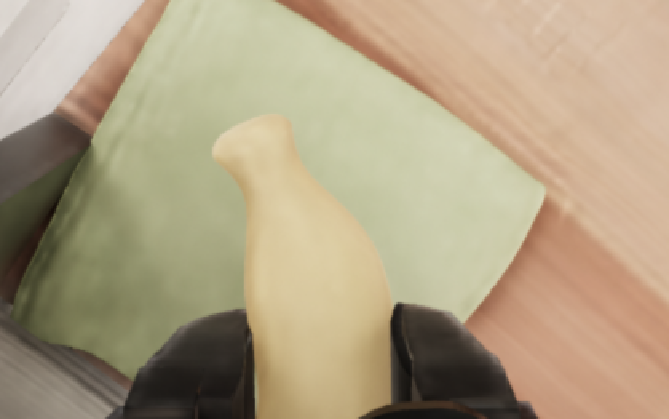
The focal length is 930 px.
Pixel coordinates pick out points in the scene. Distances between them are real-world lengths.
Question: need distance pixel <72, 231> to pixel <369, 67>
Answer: About 86 millimetres.

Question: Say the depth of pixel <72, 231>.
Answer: About 236 millimetres.

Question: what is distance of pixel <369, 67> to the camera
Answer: About 225 millimetres.

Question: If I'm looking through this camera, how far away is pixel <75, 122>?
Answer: About 235 millimetres.

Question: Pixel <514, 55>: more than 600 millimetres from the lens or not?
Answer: No.

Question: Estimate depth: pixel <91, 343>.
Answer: About 244 millimetres.

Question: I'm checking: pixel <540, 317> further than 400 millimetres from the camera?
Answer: No.

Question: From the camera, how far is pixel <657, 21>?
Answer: About 227 millimetres.

